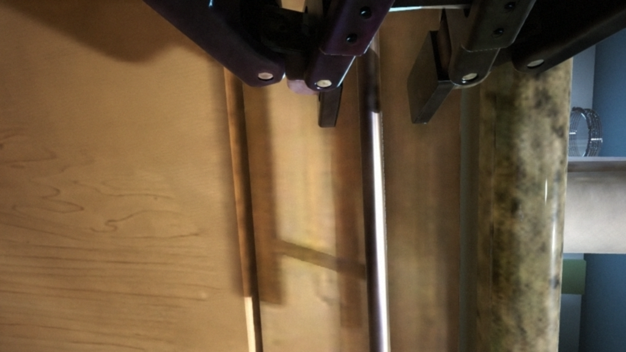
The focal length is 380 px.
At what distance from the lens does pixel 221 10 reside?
90 mm

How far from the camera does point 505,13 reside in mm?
86

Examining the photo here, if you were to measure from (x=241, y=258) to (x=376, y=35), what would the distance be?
146mm

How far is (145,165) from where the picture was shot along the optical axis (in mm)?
232

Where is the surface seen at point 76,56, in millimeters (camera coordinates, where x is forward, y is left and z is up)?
(230, 143, 72)

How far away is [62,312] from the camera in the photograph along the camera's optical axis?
0.869 feet

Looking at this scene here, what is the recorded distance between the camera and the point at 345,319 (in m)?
0.22

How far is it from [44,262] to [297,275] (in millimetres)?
179

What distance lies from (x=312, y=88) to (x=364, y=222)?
0.08 meters

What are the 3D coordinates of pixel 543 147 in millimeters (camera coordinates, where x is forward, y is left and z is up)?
(160, -97, 12)

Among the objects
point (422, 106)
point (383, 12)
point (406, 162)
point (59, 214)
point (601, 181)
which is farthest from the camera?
point (601, 181)

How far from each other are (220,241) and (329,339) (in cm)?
8.8

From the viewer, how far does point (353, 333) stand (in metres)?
0.22

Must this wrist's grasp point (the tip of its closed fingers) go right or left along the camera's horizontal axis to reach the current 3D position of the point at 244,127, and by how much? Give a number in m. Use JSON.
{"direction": "left", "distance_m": 0.067}

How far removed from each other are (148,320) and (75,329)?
0.06m

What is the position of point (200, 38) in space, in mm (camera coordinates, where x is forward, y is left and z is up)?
(94, 28, 34)

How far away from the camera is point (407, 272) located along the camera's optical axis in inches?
8.34

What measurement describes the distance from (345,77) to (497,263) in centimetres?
11.8

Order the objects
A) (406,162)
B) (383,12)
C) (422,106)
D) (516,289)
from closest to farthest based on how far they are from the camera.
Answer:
1. (383,12)
2. (422,106)
3. (516,289)
4. (406,162)

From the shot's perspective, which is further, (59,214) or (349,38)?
(59,214)

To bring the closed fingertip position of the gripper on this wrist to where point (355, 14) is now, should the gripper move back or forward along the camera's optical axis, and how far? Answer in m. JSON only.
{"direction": "back", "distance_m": 0.085}

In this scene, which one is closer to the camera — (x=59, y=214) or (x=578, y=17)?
(x=578, y=17)

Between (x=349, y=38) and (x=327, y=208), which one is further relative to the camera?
(x=327, y=208)

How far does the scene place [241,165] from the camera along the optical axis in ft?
0.74

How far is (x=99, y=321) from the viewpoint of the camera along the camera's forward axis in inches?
10.21

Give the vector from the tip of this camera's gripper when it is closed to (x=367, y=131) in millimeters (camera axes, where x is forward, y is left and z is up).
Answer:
(5, 1, -11)

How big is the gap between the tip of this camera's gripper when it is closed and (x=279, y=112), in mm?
63
